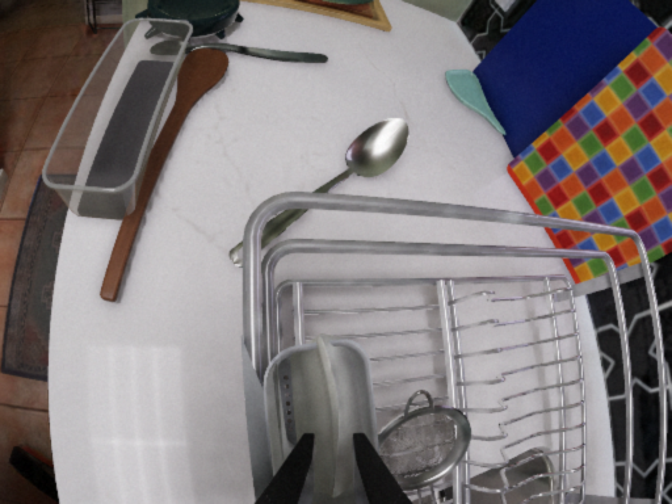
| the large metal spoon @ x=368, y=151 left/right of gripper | Right |
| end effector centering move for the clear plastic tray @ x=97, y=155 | Left 220 mm, up 113 mm |
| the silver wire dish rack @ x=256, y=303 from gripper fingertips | 65 mm |
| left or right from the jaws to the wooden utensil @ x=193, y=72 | Left |
